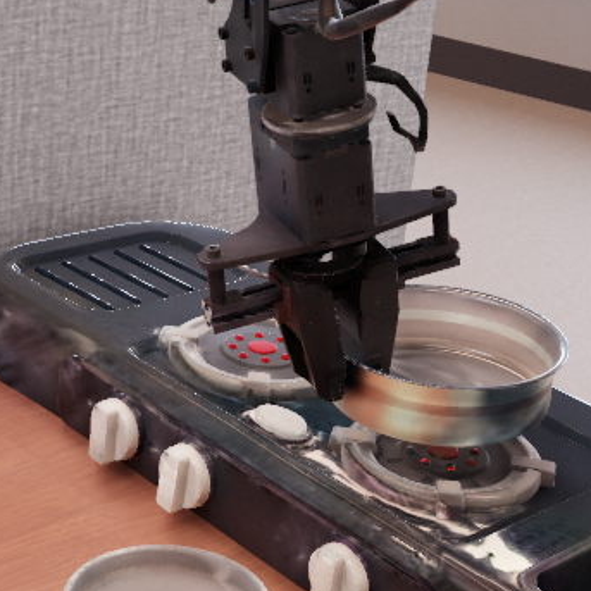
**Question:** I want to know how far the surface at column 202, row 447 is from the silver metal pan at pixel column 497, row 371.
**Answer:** 12.3 cm.

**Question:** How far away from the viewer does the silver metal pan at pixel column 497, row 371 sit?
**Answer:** 64.9 cm.

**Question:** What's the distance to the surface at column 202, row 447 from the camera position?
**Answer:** 64.1 cm.

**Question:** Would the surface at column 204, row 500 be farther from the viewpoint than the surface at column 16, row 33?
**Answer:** Nope.

